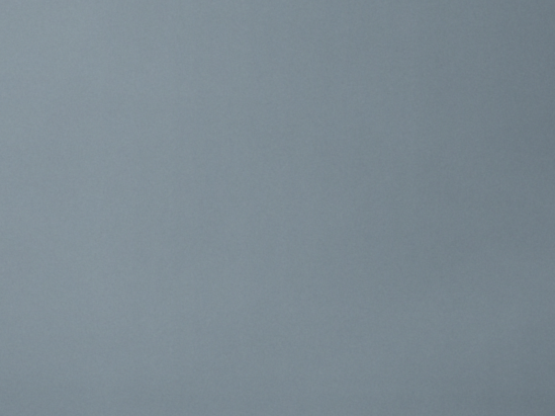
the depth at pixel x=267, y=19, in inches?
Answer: 1.9 in from the camera.
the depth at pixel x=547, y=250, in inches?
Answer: 1.9 in from the camera.
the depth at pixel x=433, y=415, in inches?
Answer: 1.9 in from the camera.
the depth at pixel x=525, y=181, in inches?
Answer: 1.9 in from the camera.
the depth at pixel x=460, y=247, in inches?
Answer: 1.9 in from the camera.
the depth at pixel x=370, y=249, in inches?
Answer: 1.9 in from the camera.
